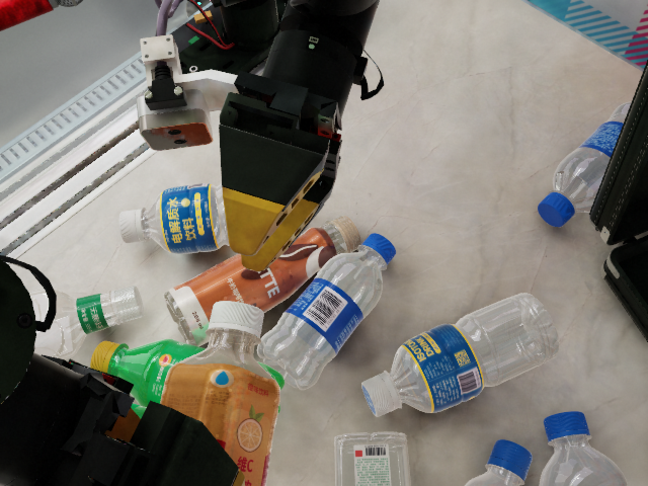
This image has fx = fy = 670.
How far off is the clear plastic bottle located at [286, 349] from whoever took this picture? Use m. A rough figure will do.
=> 0.54 m
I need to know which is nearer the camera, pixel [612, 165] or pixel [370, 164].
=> pixel [612, 165]
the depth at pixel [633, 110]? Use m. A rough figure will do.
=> 0.49 m
